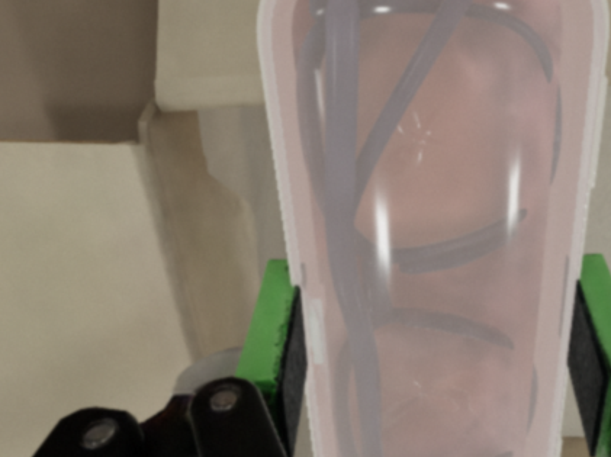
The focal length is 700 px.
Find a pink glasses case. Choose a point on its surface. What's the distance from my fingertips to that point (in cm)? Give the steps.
Where the fingertips would meet: pixel (432, 284), depth ≈ 16.3 cm
Pink glasses case: pixel (460, 330), depth ≈ 13.2 cm
Forward = object depth - fingertip depth = 13.2 - 16.3 = -3.1 cm
Right of the fingertips ≈ 0.4 cm
Down from the fingertips ≈ 0.5 cm
Distance = √(forward² + right² + down²) = √((-3.1)² + 0.4² + 0.5²) = 3.2 cm
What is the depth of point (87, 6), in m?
0.285
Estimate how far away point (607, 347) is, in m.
0.127
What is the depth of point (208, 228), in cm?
25.0
